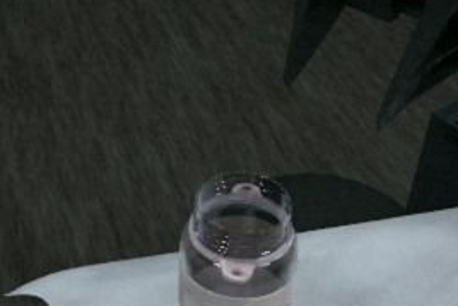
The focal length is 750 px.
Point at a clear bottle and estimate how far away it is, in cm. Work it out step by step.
Position in the image: (257, 276)
Endpoints: (178, 293), (292, 299)
Apparent size = sqrt((292 - 178)^2 + (299 - 293)^2) = 114 px
Real size ≈ 7.9 cm
Distance = focal length * real size / apparent size = 750 * 7.9 / 114 = 52.0 cm
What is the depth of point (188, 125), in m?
2.163
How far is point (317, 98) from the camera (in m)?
2.315
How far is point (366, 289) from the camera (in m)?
0.716
